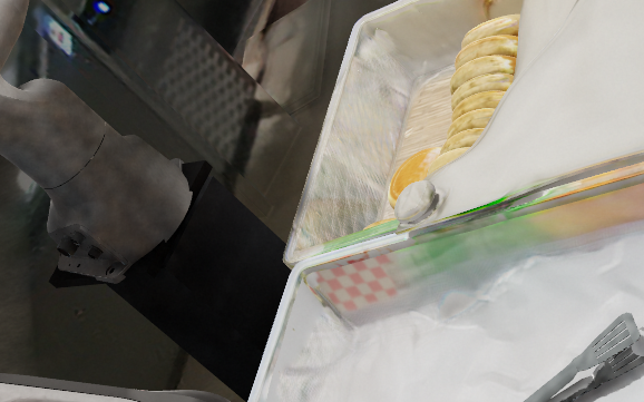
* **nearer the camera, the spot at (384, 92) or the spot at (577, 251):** the spot at (577, 251)
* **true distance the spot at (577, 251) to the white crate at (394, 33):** 0.55 m
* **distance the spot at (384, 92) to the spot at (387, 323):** 0.38 m
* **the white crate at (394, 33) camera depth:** 2.31 m
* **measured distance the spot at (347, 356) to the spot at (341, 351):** 0.01 m
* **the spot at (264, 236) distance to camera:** 2.30 m
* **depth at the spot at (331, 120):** 2.21 m
